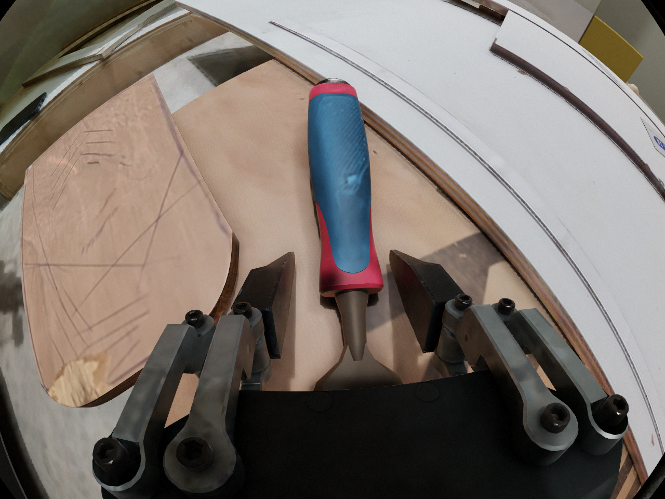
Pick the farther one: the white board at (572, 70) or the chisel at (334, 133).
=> the white board
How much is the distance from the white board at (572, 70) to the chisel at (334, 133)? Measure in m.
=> about 0.410 m
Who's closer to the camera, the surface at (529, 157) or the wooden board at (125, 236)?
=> the wooden board at (125, 236)
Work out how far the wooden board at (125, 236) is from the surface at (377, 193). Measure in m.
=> about 0.151 m
